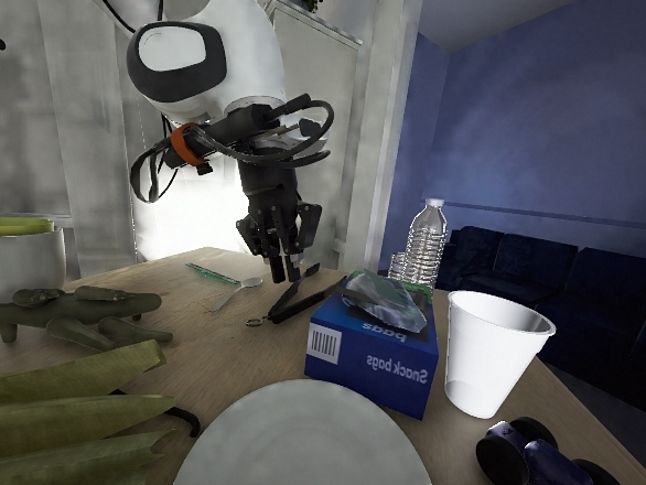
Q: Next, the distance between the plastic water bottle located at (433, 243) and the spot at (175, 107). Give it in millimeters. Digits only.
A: 412
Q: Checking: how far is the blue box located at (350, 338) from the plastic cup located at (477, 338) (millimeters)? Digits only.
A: 116
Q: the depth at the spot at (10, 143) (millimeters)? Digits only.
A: 857
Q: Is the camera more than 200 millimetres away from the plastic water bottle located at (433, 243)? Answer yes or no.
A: yes
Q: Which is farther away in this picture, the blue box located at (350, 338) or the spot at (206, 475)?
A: blue box located at (350, 338)
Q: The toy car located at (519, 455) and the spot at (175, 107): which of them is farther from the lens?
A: spot at (175, 107)
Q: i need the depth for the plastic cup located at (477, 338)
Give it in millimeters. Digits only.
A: 213
